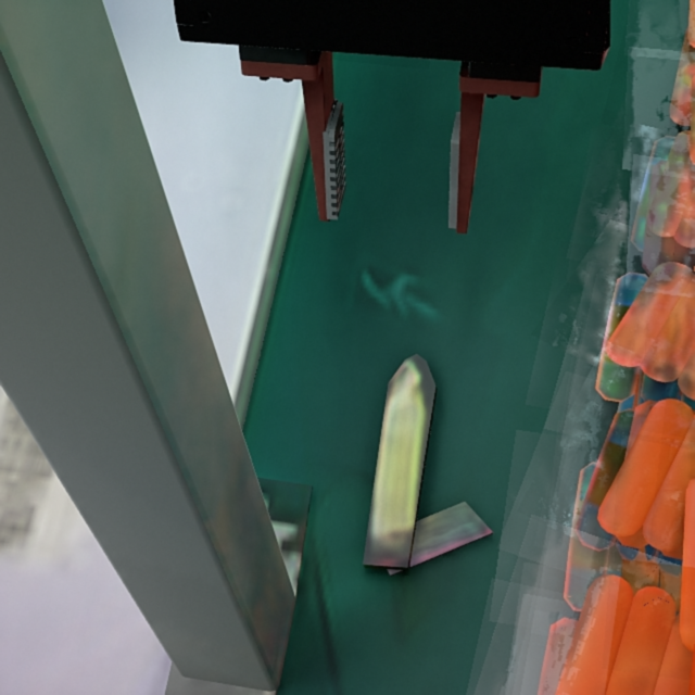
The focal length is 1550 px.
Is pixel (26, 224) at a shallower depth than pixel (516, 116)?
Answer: Yes
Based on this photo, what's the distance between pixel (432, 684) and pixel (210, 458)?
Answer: 20.3 centimeters
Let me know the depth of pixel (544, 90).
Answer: 71.5 centimeters
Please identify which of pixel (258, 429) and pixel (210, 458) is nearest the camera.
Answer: Pixel (210, 458)
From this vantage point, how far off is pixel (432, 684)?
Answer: 59.3 centimeters
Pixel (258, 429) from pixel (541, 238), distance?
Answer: 15.1 centimeters
